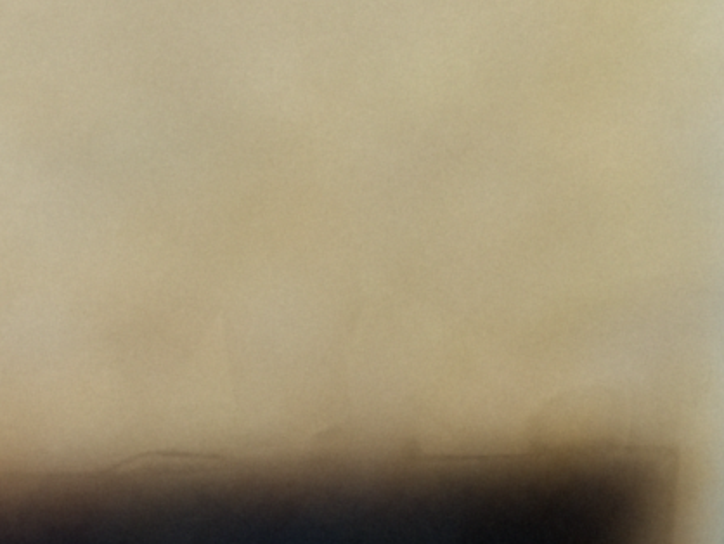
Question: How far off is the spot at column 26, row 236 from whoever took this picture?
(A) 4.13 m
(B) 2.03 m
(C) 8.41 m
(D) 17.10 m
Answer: A

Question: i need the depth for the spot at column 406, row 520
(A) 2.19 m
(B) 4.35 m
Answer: B

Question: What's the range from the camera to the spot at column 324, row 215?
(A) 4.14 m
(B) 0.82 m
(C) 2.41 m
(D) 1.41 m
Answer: A

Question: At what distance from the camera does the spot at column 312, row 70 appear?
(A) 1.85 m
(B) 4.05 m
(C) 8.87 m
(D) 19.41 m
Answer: B

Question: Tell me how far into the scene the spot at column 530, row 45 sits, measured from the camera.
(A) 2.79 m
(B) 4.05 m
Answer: B

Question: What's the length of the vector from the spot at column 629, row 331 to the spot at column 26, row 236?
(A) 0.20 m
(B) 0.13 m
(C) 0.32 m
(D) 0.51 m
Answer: D

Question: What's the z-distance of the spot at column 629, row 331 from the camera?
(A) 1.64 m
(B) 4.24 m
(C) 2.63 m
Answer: B

